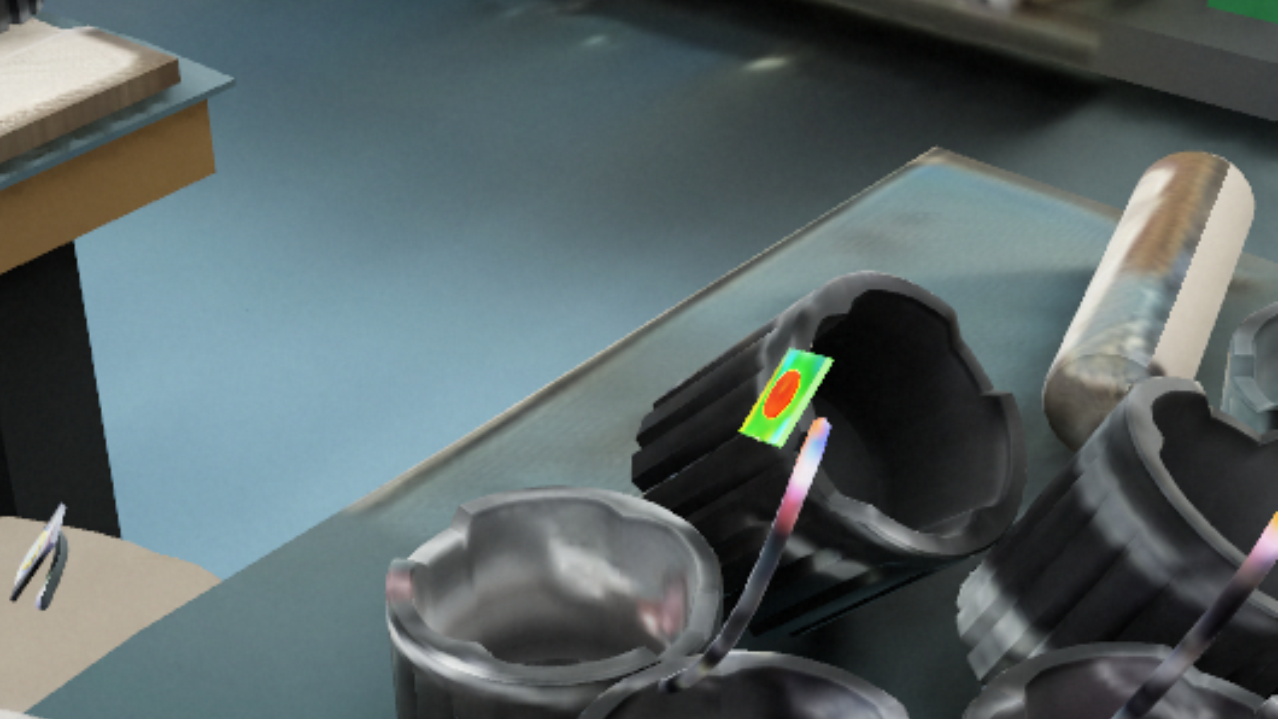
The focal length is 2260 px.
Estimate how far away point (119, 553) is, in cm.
64.8
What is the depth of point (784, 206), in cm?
222.8
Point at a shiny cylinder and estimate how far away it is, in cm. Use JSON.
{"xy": [1151, 336], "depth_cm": 52.0}
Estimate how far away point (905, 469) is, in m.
0.478
